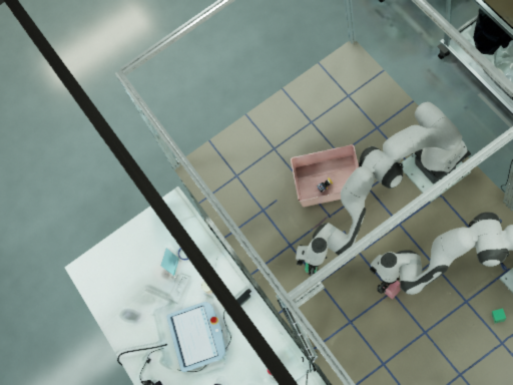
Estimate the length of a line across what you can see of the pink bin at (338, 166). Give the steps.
True size ≈ 25.7 cm
Opposite edges: (321, 151), (332, 201)
Apparent size = √((332 − 321)² + (201 − 151)²) = 51 px
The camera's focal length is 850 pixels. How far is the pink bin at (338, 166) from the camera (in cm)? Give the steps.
Depth = focal length × true size ÷ apparent size = 850 × 25.7 ÷ 51 = 428.3 cm
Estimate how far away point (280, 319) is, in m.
4.74
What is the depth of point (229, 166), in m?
4.37
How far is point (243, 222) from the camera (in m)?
4.24
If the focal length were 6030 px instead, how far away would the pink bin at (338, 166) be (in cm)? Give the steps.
Depth = focal length × true size ÷ apparent size = 6030 × 25.7 ÷ 51 = 3038.6 cm
